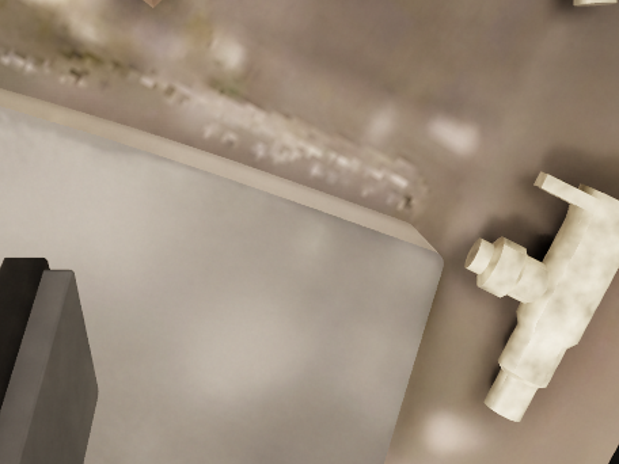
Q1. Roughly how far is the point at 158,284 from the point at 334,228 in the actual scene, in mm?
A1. 31

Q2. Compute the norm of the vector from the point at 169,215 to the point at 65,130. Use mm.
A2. 22

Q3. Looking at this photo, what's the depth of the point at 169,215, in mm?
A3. 174

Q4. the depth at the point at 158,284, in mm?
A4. 175

